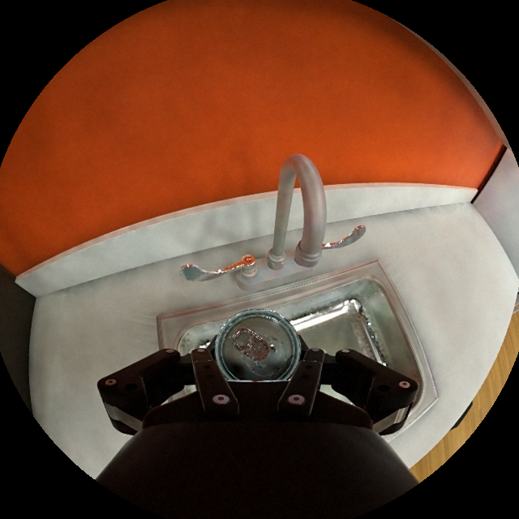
Prompt: In the camera on the hand, the faucet handle at (200,274) is how much up or down from the gripper center line (mm)?
Response: Up: 59 millimeters.

Prompt: What lateral correction lines the TCP up with the faucet handle at (200,274) (mm)?
Response: Left: 83 millimeters.

Prompt: How far does the hand need to go straight ahead to be even with the faucet handle at (200,274) (mm)?
Response: Approx. 109 millimeters.

